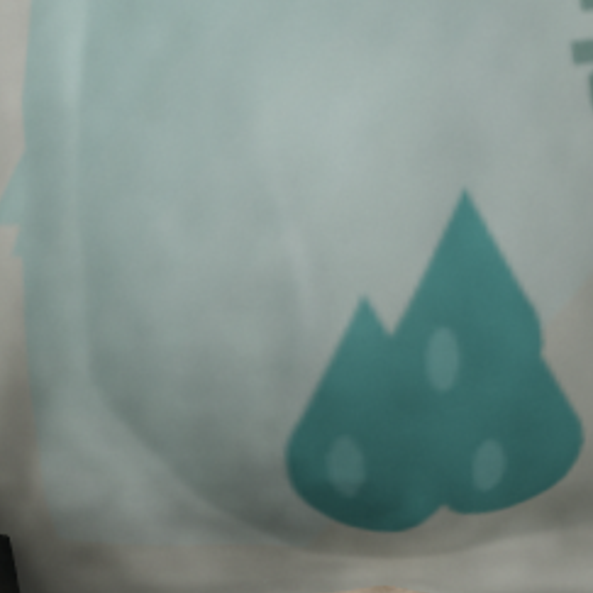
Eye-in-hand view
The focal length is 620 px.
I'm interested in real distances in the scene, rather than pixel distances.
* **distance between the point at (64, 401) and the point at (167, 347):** 13 mm
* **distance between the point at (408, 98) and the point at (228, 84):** 14 mm
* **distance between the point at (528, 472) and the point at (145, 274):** 35 mm
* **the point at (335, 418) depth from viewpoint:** 47 mm
